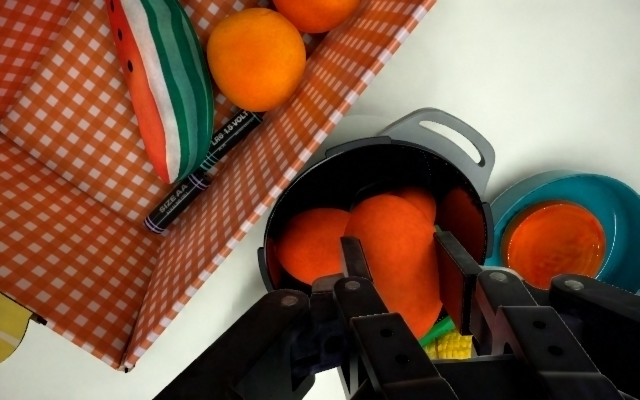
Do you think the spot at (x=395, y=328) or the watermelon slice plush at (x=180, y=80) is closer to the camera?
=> The spot at (x=395, y=328)
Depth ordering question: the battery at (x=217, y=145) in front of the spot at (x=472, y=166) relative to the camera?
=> No
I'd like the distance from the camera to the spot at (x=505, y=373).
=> 3.5 inches
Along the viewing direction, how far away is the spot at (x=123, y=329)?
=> 9.1 inches
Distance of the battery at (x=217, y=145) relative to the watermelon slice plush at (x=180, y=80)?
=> 1.8 inches
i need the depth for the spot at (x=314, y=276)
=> 9.1 inches
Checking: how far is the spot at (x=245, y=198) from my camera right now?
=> 8.4 inches
